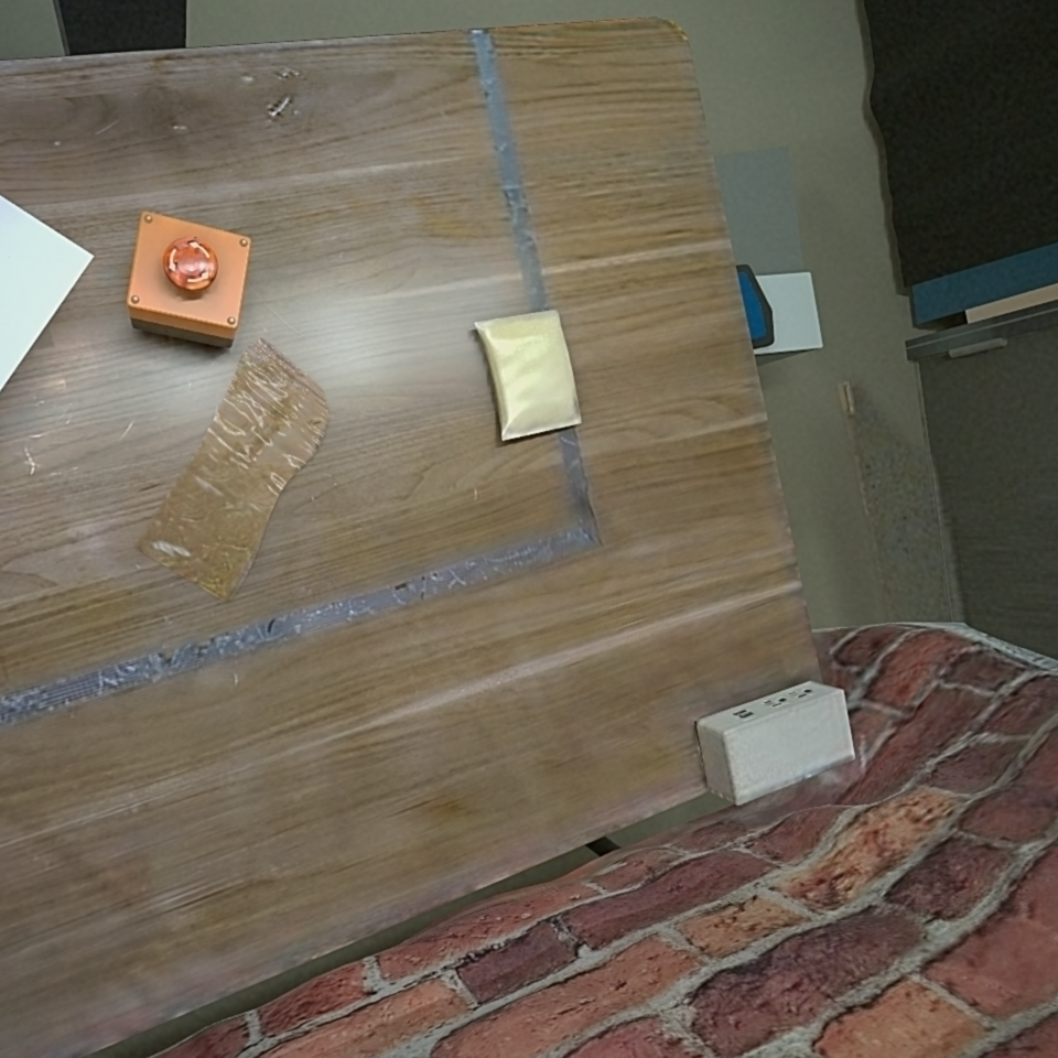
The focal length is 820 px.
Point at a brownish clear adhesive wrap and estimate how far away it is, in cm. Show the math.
Location: (274, 435)
Edges: (182, 576), (298, 368)
Size in the image = sqrt((298 - 182)^2 + (576 - 368)^2) = 238 px
Physical size ≈ 19.1 cm
Depth = focal length * physical size / size in the image = 820 * 19.1 / 238 = 65.8 cm
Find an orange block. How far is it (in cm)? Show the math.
Location: (197, 300)
Edges: (175, 337), (199, 224)
Size in the image = sqrt((199 - 175)^2 + (337 - 224)^2) = 116 px
Physical size ≈ 8.8 cm
Depth = focal length * physical size / size in the image = 820 * 8.8 / 116 = 62.2 cm
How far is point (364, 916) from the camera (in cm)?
68.6
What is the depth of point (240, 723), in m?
0.658
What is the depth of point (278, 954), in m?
0.665
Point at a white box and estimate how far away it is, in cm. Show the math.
Location: (734, 766)
Edges: (704, 767), (848, 716)
Size in the image = sqrt((848 - 704)^2 + (767 - 716)^2) = 153 px
Physical size ≈ 14.6 cm
Depth = focal length * physical size / size in the image = 820 * 14.6 / 153 = 78.2 cm
